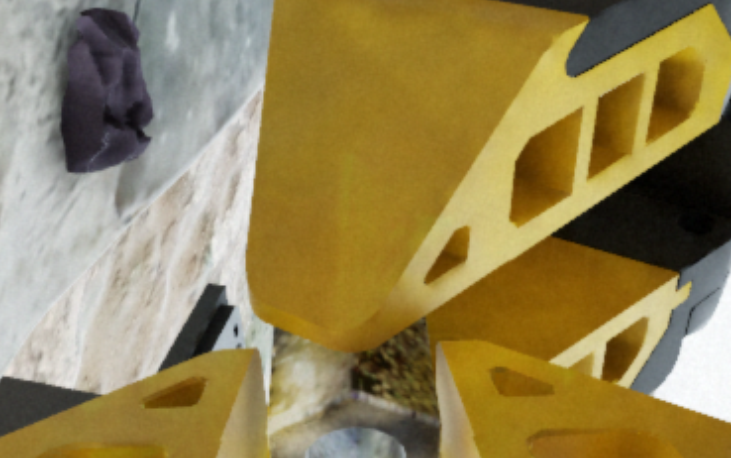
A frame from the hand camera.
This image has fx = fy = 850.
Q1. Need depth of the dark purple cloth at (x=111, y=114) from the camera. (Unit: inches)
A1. 14.8 inches

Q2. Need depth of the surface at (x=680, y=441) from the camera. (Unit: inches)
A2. 2.7 inches

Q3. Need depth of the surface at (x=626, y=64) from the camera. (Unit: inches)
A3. 3.6 inches

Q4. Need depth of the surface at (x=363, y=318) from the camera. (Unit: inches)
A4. 3.3 inches

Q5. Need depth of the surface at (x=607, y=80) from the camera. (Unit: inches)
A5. 3.5 inches

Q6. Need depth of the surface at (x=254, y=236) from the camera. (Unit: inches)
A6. 3.5 inches

